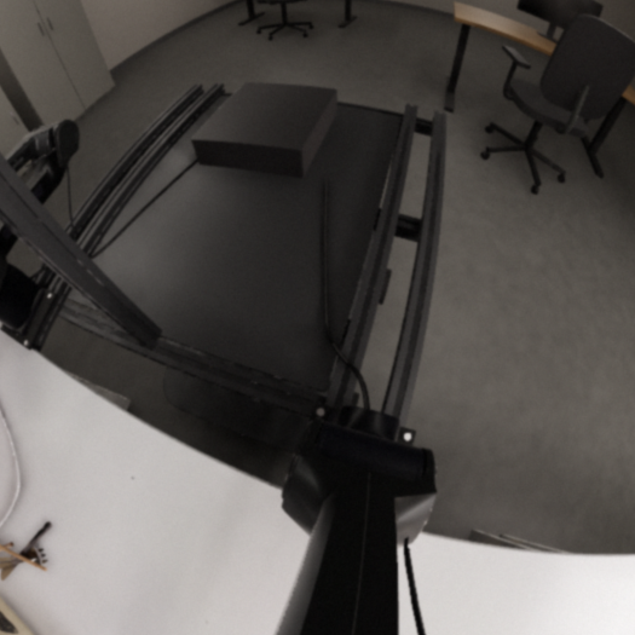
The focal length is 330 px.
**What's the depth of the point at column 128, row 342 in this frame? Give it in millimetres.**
roughly 453 mm

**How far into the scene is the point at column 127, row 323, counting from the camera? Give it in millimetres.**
roughly 368 mm

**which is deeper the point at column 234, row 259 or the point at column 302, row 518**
the point at column 234, row 259

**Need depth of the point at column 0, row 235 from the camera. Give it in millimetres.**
roughly 336 mm

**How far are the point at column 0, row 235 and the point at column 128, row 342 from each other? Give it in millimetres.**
roughly 289 mm

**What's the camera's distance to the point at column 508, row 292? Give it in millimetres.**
roughly 1307 mm

